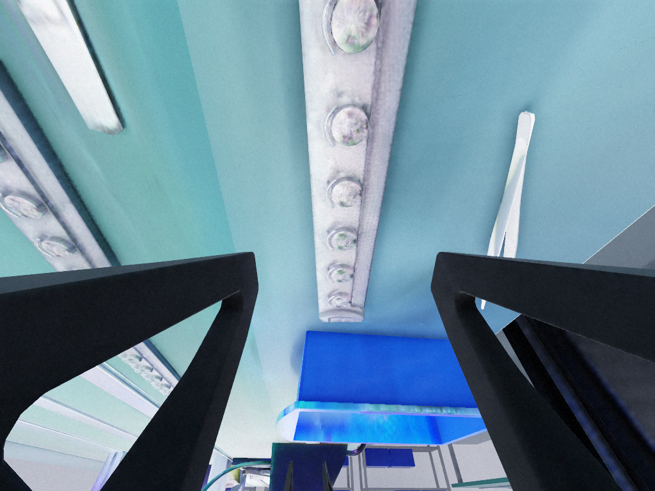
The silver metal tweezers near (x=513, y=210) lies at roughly 141 mm from the camera.
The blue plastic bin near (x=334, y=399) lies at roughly 203 mm from the camera.
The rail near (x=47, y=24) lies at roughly 88 mm from the camera.
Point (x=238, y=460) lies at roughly 941 mm from the camera.
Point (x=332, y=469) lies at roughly 679 mm from the camera.
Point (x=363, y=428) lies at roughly 306 mm from the camera.
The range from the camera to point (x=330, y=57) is 89 mm.
